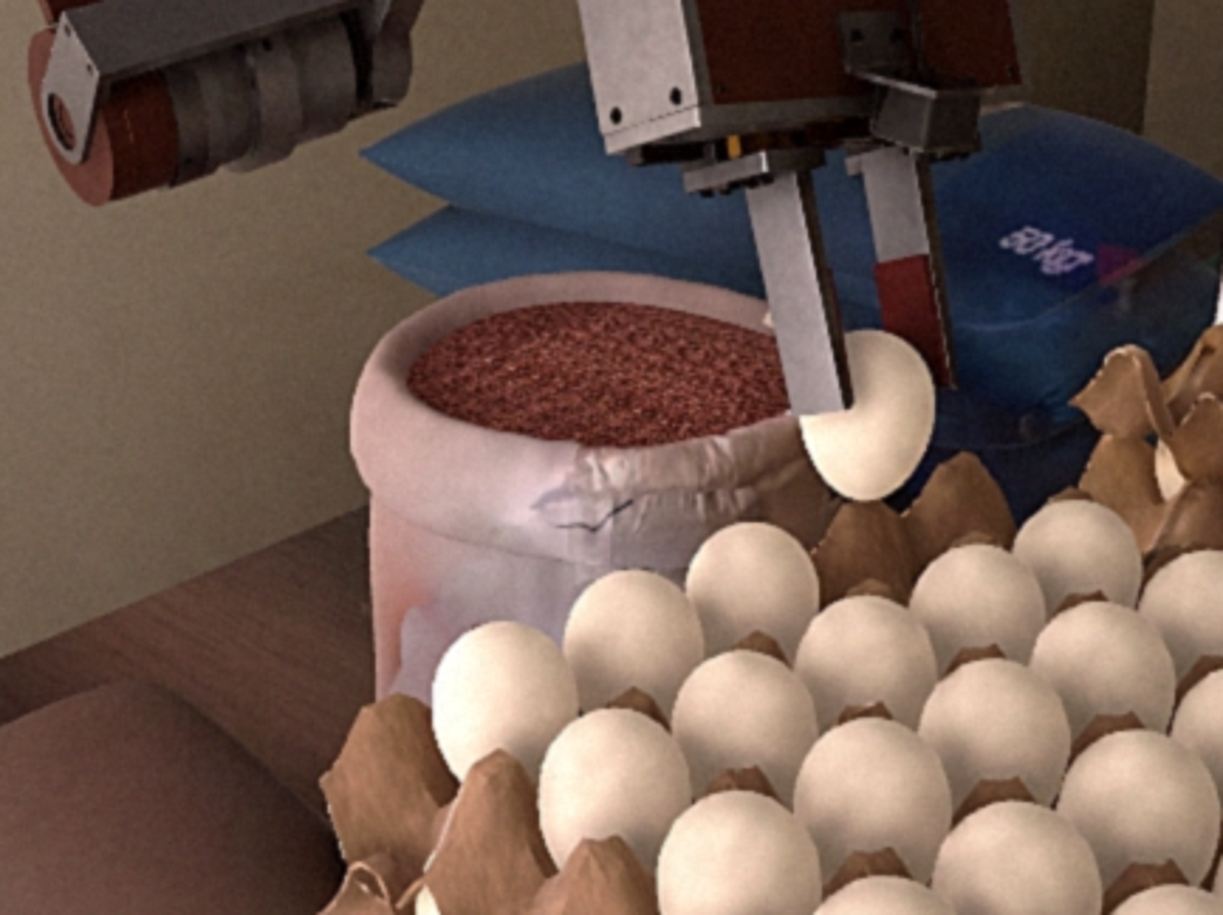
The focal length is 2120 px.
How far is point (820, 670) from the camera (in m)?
0.619
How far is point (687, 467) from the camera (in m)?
1.622
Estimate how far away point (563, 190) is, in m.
2.265
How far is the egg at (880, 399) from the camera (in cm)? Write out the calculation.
Physical span ≈ 5.0 cm
Edge pixels: (834, 488), (909, 347)
Span in pixels = √((909 - 834)² + (488 - 347)²) = 160 px
Depth = focal length × physical span / span in pixels = 2120 × 5.0 / 160 = 66.2 cm
